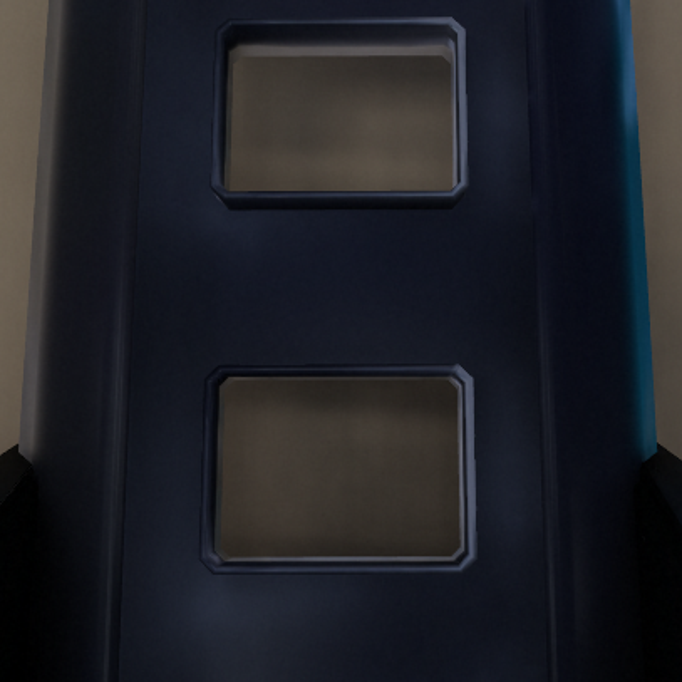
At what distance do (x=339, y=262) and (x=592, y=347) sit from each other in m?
0.029

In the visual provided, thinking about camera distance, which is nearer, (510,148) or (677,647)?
(677,647)

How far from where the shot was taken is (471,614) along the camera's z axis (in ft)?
0.297

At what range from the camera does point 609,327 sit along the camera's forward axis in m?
0.082

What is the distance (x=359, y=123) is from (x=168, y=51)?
4.2 centimetres

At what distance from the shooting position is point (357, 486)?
127mm

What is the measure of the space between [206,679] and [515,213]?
5.7 centimetres

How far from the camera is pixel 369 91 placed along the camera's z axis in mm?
136

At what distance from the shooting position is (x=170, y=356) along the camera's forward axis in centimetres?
9.5

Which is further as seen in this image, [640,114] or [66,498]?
[640,114]

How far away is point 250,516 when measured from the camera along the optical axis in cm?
12.7

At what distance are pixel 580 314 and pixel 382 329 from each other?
0.073 ft

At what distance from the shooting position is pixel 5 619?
7.8cm

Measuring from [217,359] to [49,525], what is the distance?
2.3 centimetres

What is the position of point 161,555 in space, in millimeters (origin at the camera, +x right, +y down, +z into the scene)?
(-18, 22, 92)

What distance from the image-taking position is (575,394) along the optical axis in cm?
7.9

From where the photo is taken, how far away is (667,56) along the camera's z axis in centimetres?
13.5

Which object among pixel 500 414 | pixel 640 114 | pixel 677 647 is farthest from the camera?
pixel 640 114

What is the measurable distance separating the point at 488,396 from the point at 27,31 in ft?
0.314

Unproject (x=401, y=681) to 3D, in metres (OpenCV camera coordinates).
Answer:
(0.006, 0.034, 0.090)

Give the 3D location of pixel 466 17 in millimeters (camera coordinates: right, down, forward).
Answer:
(14, -36, 99)

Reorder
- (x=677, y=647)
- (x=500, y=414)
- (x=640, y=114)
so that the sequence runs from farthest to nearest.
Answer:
(x=640, y=114)
(x=500, y=414)
(x=677, y=647)

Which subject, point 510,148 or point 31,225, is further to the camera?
point 31,225
